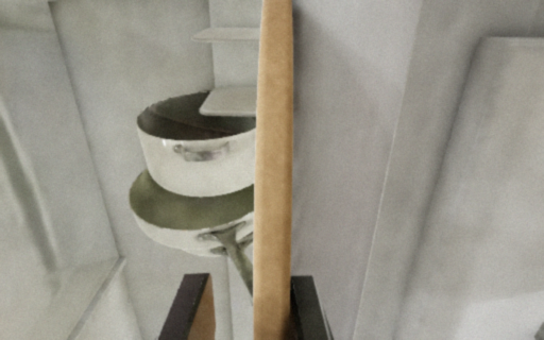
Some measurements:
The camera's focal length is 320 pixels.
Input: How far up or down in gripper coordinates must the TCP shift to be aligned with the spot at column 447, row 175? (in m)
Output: It's 0.014m up in the gripper's frame.
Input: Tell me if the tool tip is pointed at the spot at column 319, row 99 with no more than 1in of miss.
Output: no
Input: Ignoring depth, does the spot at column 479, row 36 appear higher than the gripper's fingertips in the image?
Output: Yes.
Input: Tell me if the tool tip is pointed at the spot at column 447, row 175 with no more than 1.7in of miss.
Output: no
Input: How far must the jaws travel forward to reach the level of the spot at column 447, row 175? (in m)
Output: 0.068m.
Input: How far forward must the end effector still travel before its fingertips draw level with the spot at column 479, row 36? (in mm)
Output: Around 67mm to go.
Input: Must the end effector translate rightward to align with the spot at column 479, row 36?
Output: yes
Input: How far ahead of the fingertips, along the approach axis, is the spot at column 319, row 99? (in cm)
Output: The spot at column 319, row 99: 3.2cm.
